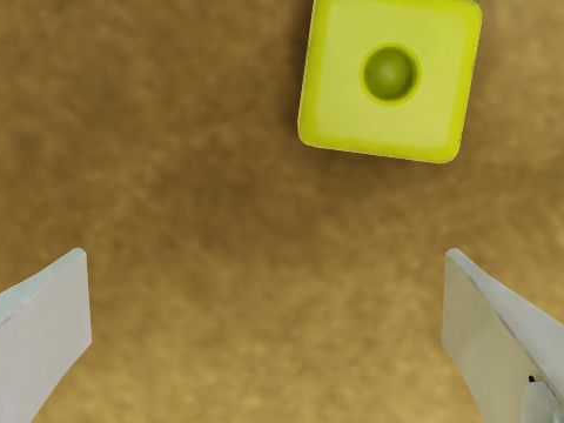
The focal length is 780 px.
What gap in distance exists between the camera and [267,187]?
0.661ft

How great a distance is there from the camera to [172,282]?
20.7 centimetres

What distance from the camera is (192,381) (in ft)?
0.70

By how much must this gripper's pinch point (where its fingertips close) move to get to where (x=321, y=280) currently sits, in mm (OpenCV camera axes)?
(13, 3, 63)

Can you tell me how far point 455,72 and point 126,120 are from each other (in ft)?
0.28

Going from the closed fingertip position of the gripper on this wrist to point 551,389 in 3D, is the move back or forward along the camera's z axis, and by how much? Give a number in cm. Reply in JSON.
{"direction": "back", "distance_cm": 5.9}

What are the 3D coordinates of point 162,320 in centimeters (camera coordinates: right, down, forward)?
(-3.2, 2.9, 20.9)

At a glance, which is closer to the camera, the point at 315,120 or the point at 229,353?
the point at 315,120

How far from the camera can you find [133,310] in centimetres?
20.9

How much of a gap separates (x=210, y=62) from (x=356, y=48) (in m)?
0.05

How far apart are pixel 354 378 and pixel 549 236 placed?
6.5 cm

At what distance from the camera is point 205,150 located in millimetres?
200

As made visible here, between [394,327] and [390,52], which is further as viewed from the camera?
[394,327]

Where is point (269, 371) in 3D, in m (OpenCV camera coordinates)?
(-0.003, 0.044, 0.212)

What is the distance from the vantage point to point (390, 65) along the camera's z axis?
169mm

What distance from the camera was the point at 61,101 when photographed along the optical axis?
0.649 feet

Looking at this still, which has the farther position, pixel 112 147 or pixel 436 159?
pixel 112 147

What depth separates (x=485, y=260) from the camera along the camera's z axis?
204mm

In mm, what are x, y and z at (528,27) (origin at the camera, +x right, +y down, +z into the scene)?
(61, -46, 192)

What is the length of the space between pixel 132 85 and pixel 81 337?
8.0 centimetres

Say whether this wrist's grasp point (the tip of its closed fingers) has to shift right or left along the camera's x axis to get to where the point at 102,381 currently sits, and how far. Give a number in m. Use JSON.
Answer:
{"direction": "left", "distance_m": 0.046}

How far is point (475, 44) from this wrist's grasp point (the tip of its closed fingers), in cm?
6.8

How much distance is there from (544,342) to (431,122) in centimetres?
7.6

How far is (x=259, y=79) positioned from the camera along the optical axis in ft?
0.64

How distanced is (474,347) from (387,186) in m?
0.09
